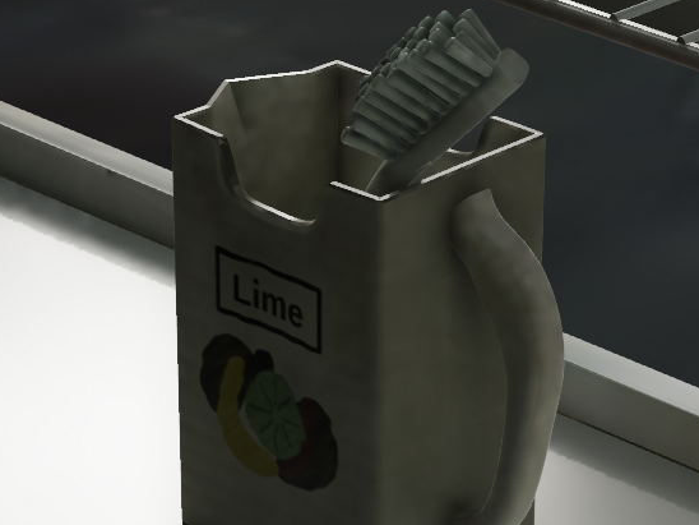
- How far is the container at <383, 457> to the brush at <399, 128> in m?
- 0.13 metres.
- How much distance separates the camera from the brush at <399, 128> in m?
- 1.32 metres.
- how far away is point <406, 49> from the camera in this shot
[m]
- 1.30 metres.
